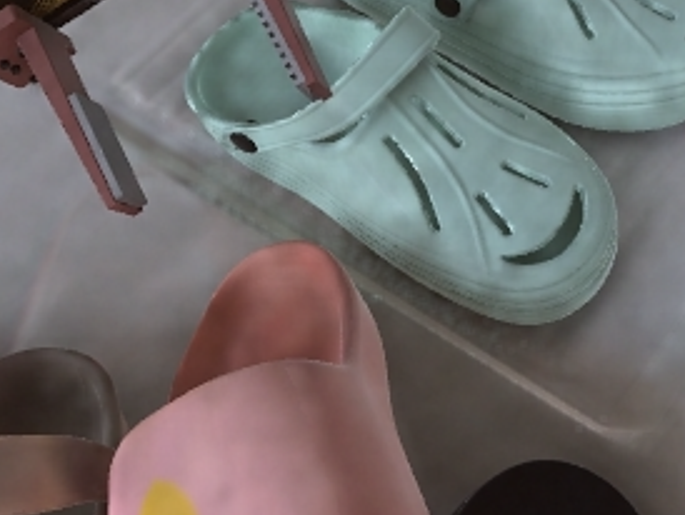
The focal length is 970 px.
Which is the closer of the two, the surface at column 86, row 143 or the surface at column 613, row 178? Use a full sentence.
Out of the surface at column 86, row 143 and the surface at column 613, row 178, closest to the camera is the surface at column 86, row 143.
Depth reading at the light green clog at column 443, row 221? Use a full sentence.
The scene depth at the light green clog at column 443, row 221 is 42.3 cm.
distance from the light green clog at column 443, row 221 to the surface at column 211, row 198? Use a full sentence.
In the real scene, the light green clog at column 443, row 221 and the surface at column 211, row 198 are separated by 12.6 cm, point to point.
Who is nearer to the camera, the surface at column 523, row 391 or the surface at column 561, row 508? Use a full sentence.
When the surface at column 523, row 391 and the surface at column 561, row 508 are compared by distance to the camera, the closer is the surface at column 561, row 508.
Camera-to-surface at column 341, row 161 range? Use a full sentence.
Judging by eye, the surface at column 341, row 161 is 43.1 cm from the camera.
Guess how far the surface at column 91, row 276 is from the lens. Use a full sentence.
Seen from the camera, the surface at column 91, row 276 lies at a depth of 46.7 cm.
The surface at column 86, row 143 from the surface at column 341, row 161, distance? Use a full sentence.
As the crow flies, the surface at column 86, row 143 to the surface at column 341, row 161 is 13.8 cm.
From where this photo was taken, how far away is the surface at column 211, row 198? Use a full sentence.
The camera is separated from the surface at column 211, row 198 by 48.4 cm.
